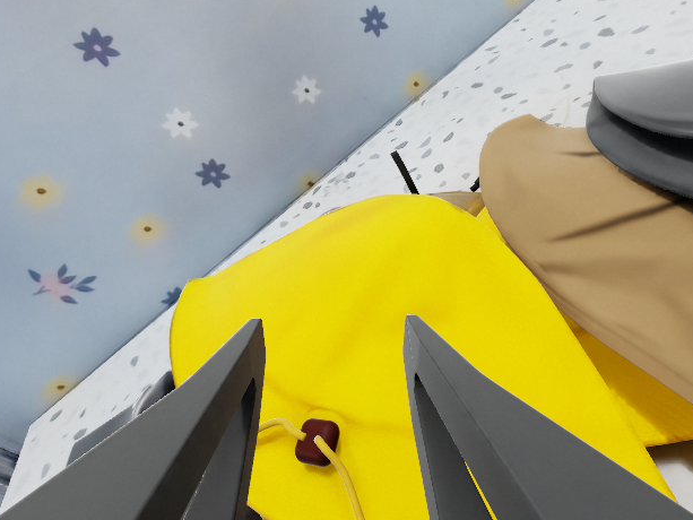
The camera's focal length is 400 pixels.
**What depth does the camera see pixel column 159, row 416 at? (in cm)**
6.5 centimetres

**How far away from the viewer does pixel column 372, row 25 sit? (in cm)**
50.0 centimetres

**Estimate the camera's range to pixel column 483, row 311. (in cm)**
18.2 centimetres

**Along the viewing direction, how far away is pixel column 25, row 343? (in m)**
0.503 metres

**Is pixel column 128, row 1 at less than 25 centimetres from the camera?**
No

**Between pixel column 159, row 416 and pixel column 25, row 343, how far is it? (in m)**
0.571 metres

